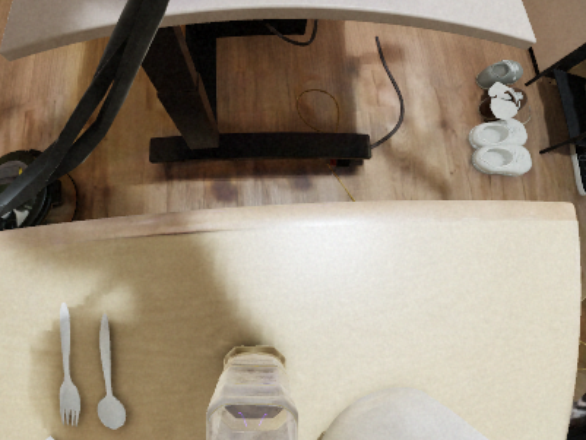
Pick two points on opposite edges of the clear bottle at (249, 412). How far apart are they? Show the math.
Real size: about 5.7 cm
Edges: (206, 412), (298, 412)
Apparent size = 298 - 206 = 92 px
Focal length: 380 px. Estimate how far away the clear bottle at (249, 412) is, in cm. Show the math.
Depth = focal length * real size / apparent size = 380 * 5.7 / 92 = 23.5 cm
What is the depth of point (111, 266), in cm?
38.3
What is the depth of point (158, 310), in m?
0.38
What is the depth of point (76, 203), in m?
1.10
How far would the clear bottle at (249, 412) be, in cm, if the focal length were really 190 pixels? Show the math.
Depth = focal length * real size / apparent size = 190 * 5.7 / 92 = 11.8 cm
